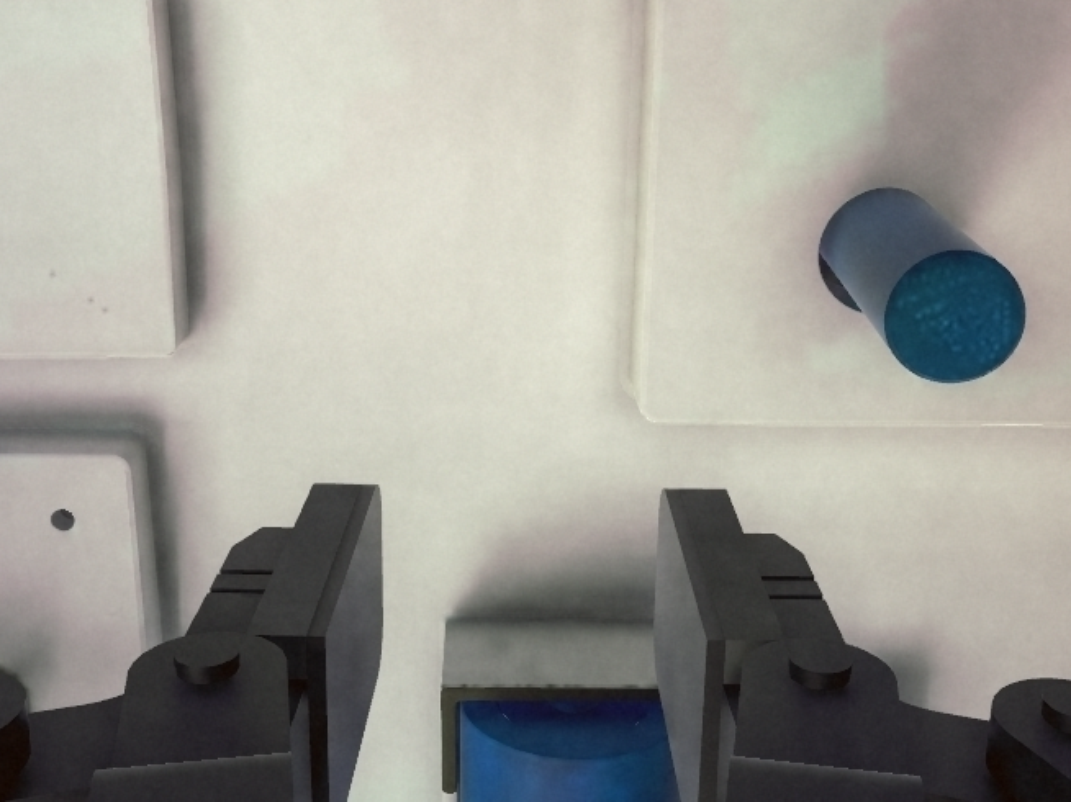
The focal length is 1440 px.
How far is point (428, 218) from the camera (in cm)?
20.4
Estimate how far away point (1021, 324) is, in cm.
16.0
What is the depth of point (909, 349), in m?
0.161
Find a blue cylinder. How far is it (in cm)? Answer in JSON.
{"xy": [980, 303], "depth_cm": 15.9}
